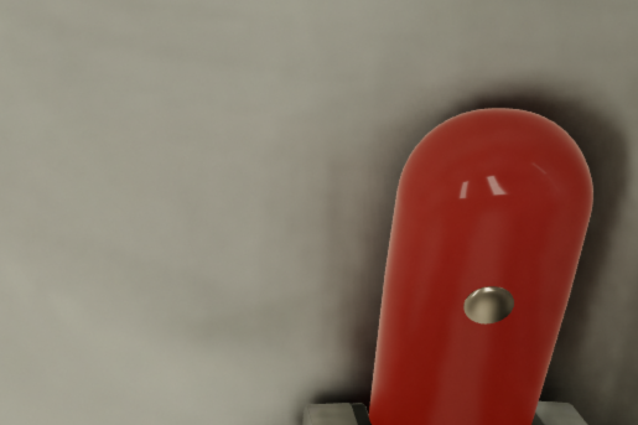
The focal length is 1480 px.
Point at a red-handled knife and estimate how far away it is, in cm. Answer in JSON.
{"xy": [486, 259], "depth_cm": 13.4}
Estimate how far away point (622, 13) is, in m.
0.134
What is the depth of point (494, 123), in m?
0.131
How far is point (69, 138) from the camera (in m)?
0.142
